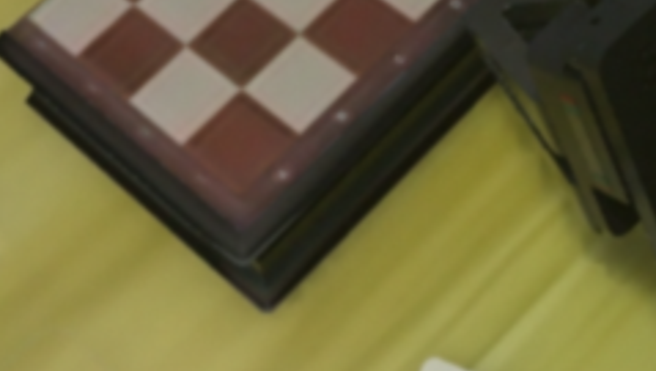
- How far does the point at (160, 17) lie from the point of view of this shot?
- Depth: 40.7 centimetres.
- Camera-to-point at (264, 78) range?
- Maybe 39.2 centimetres.
- Find the depth of the point at (133, 100).
- Its depth is about 39.4 centimetres.
- Depth estimate for the point at (281, 215), please.
- Maybe 36.9 centimetres.
- As seen in the photo, which lies farther from the camera: the point at (209, 86) or the point at (522, 72)?
- The more distant is the point at (209, 86).
